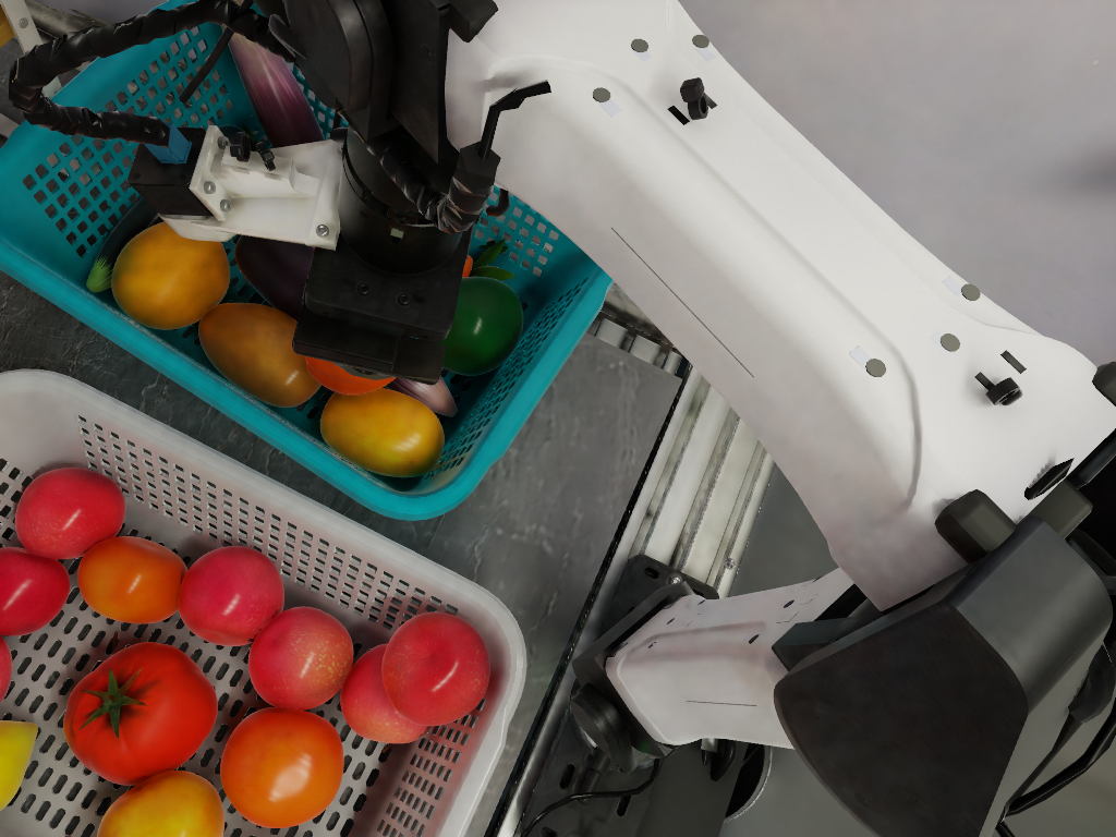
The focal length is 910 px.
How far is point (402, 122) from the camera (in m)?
0.281
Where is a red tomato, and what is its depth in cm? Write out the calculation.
Pixel: (102, 727)
Edge pixels: (99, 665), (180, 765)
Size in the image = √((180 - 99)² + (765 - 665)²) = 129 px
True size ≈ 7.5 cm
Depth = focal length × true size / size in the image = 910 × 7.5 / 129 = 52.9 cm
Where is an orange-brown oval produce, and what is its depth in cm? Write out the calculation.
Pixel: (240, 329)
Edge pixels: (237, 303), (277, 406)
Size in the image = √((277 - 237)² + (406 - 303)²) = 110 px
True size ≈ 7.6 cm
Depth = focal length × true size / size in the image = 910 × 7.6 / 110 = 62.9 cm
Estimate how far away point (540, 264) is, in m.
0.683
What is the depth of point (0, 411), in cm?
51.3
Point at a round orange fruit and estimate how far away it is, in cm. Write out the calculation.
Pixel: (289, 786)
Edge pixels: (220, 767), (343, 767)
Size in the image = 343 - 220 = 123 px
True size ≈ 6.8 cm
Depth = focal length × true size / size in the image = 910 × 6.8 / 123 = 50.3 cm
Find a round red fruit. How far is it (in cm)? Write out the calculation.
Pixel: (431, 656)
Edge pixels: (435, 612), (435, 725)
Size in the image = 725 - 612 = 113 px
True size ≈ 6.1 cm
Depth = focal length × true size / size in the image = 910 × 6.1 / 113 = 49.1 cm
